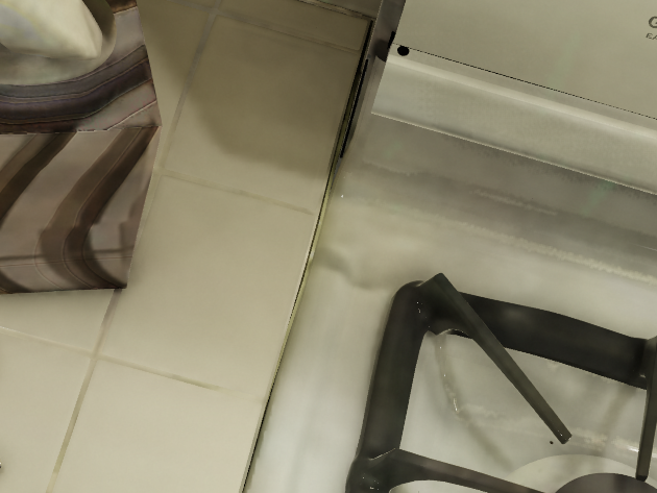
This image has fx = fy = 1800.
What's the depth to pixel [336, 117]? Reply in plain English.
Relative to the camera, pixel [336, 117] sits at a depth of 93.7 cm.
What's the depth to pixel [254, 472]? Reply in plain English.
Relative to the camera, pixel [254, 472] sits at a depth of 83.0 cm.
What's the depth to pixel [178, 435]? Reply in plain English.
Relative to the camera, pixel [178, 435] sits at a depth of 82.2 cm.
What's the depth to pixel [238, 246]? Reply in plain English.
Relative to the camera, pixel [238, 246] sits at a depth of 88.4 cm.
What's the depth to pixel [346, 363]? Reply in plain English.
Relative to the camera, pixel [346, 363] sits at a depth of 87.6 cm.
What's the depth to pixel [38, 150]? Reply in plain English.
Relative to the camera, pixel [38, 150] sits at a depth of 75.2 cm.
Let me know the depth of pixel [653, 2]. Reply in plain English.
In this image, the depth of pixel [653, 2] is roughly 76.0 cm.
